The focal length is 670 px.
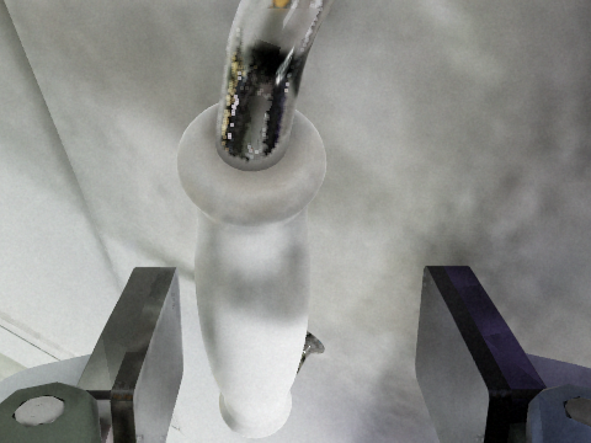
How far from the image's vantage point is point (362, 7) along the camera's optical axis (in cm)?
8.5

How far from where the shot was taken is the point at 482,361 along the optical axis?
3.34 inches

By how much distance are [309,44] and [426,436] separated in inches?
6.19

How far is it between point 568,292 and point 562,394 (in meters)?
0.039

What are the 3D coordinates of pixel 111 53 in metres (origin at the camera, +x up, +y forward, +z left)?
(0.030, 0.120, 0.033)

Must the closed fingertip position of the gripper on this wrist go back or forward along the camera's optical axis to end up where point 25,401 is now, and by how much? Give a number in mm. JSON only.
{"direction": "back", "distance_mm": 47}

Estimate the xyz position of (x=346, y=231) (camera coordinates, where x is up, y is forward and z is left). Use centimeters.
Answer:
(-0.2, 12.9, -1.0)

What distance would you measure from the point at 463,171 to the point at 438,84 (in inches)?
0.64

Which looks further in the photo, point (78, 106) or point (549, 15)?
point (78, 106)

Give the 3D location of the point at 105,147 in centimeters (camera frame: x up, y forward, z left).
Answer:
(1.7, 15.1, 4.3)

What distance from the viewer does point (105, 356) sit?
8.5 centimetres

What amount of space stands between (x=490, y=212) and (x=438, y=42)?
0.103ft

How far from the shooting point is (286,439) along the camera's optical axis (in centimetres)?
28.2

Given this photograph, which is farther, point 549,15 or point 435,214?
point 435,214

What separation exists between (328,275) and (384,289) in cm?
1.4

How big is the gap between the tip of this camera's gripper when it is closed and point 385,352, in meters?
0.052

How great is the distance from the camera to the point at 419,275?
128 millimetres

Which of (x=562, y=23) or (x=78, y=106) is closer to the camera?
(x=562, y=23)

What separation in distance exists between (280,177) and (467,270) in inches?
2.00

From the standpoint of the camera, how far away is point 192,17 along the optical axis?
0.102 m

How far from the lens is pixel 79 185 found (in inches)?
7.17

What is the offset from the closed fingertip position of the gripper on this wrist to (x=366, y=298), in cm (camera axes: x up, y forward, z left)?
(0.0, 2.8, -1.5)

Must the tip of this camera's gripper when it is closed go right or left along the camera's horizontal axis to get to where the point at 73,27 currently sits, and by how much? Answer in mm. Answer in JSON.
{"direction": "left", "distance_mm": 41}

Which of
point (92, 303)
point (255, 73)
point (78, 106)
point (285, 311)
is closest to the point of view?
point (255, 73)

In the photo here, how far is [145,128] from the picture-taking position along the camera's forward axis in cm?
13.5

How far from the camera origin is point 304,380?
0.210 meters

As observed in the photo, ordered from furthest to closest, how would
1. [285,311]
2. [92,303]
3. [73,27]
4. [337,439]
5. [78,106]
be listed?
[92,303]
[337,439]
[78,106]
[73,27]
[285,311]
